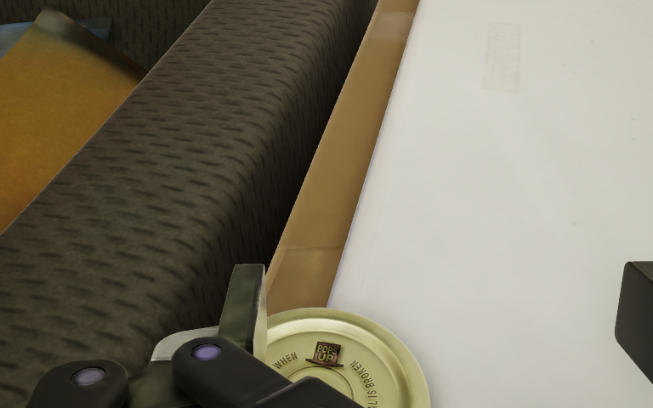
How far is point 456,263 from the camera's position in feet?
0.79

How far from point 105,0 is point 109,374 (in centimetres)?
69.1

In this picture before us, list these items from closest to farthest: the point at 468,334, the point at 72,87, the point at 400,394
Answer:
the point at 400,394 < the point at 468,334 < the point at 72,87

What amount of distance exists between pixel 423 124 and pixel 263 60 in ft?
0.65

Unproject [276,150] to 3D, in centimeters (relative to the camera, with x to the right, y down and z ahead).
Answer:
(-3.2, -3.4, 42.8)

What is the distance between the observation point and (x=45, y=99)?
21.99 inches

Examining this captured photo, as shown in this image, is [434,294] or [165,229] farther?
[165,229]

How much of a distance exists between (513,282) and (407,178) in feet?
0.22

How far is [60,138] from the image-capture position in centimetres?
53.7

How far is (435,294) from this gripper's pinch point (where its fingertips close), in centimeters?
5.9

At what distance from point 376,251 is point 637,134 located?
0.14m

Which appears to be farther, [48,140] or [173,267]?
[48,140]

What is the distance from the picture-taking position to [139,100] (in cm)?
43.5

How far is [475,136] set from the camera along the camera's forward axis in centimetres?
29.9

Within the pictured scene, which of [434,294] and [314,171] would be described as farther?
[314,171]

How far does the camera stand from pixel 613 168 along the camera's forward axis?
279mm

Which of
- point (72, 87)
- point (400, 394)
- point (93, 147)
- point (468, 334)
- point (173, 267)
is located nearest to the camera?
point (400, 394)

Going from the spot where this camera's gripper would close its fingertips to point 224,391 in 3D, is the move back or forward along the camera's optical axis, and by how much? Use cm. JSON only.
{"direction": "back", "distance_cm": 7.1}

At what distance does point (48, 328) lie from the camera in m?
0.29

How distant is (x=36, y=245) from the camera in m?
0.33

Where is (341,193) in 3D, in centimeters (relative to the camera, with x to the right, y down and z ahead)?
(0.8, -0.5, 33.5)

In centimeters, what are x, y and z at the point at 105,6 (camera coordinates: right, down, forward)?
(-24.1, -21.6, 72.2)

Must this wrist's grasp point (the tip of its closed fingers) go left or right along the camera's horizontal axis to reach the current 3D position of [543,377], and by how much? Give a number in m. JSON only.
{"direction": "right", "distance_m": 0.038}

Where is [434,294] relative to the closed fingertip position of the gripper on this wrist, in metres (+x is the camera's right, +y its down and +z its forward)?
(0.009, 0.013, 0.056)

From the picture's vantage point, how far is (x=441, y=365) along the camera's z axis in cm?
20.7

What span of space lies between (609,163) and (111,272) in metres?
0.23

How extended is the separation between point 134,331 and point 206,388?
0.20 m
